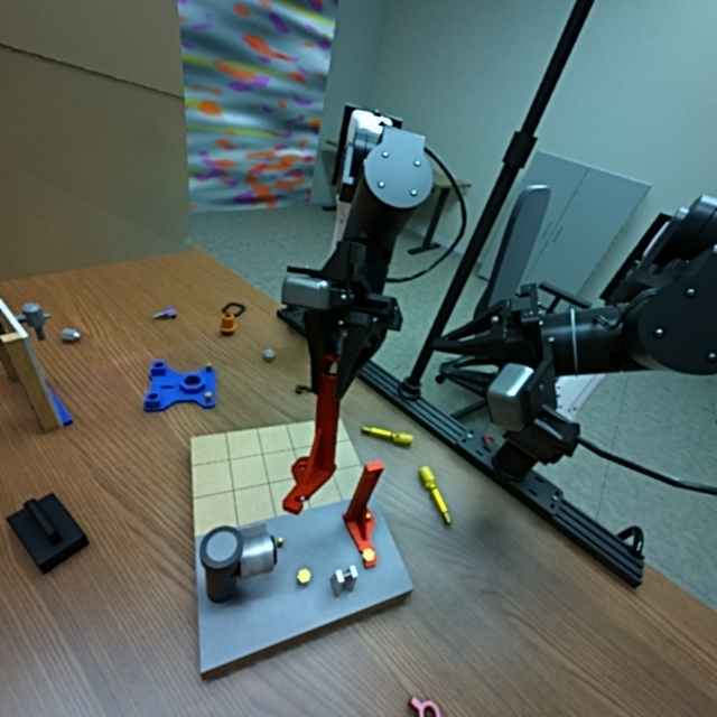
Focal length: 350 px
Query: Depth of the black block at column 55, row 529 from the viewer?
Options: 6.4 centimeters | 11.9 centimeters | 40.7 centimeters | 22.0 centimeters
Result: 40.7 centimeters
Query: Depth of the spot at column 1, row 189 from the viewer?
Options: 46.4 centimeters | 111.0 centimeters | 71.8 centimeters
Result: 71.8 centimeters
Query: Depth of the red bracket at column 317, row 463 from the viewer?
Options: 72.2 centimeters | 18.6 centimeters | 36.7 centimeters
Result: 36.7 centimeters
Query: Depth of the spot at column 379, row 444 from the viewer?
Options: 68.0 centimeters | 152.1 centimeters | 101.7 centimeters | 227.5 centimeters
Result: 68.0 centimeters
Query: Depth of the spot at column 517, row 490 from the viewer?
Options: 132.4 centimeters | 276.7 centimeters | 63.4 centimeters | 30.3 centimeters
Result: 63.4 centimeters
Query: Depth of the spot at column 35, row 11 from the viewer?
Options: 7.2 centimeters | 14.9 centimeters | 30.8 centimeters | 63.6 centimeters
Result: 63.6 centimeters
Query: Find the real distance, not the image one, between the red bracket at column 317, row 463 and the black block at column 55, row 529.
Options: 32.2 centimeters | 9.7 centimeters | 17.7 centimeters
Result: 32.2 centimeters
